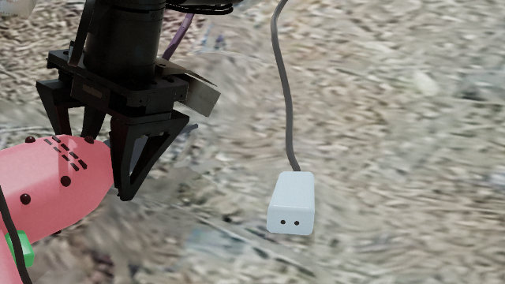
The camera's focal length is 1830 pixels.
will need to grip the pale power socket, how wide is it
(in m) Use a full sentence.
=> The width of the pale power socket is 0.04 m.
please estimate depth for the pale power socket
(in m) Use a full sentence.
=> Looking through the camera, the pale power socket is about 1.46 m away.
